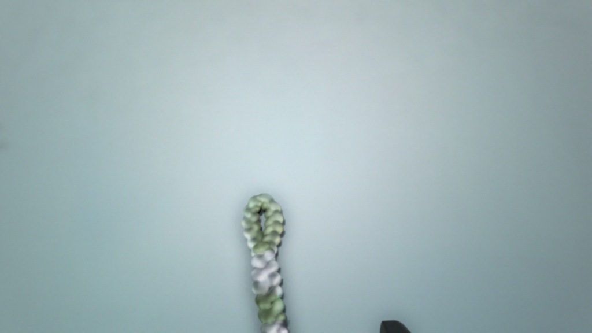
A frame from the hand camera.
Tell me the distance from the viewpoint to the spot at pixel <21, 191>. Answer in m. -> 0.141 m
Report the point-to-point distance between the spot at pixel <543, 235> and the spot at pixel <206, 121>. Answer in m. -> 0.073 m
Give me the range from the camera to the spot at pixel <432, 111>. Answer in m. -> 0.149 m
